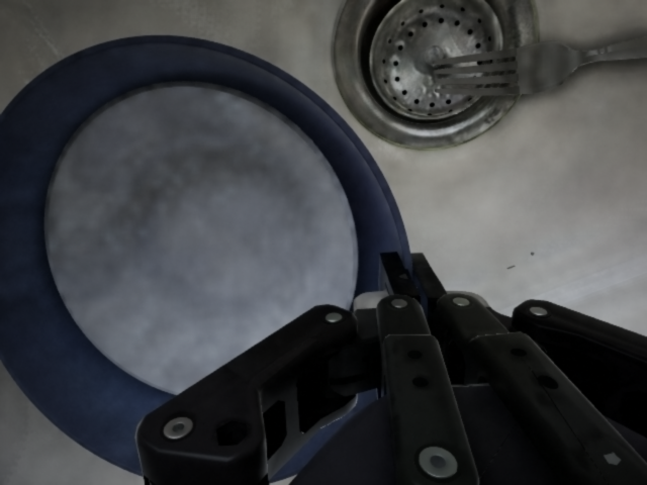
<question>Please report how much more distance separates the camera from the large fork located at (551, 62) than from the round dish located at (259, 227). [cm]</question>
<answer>approximately 3.7 centimeters</answer>
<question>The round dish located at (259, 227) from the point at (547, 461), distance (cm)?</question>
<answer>approximately 16.4 centimeters</answer>
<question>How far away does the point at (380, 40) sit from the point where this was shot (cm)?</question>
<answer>approximately 29.8 centimeters</answer>
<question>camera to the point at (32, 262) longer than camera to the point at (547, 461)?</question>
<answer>yes</answer>
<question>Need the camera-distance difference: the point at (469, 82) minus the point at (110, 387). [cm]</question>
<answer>approximately 4.4 centimeters</answer>
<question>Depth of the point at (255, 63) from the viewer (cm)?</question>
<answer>approximately 14.2 centimeters</answer>
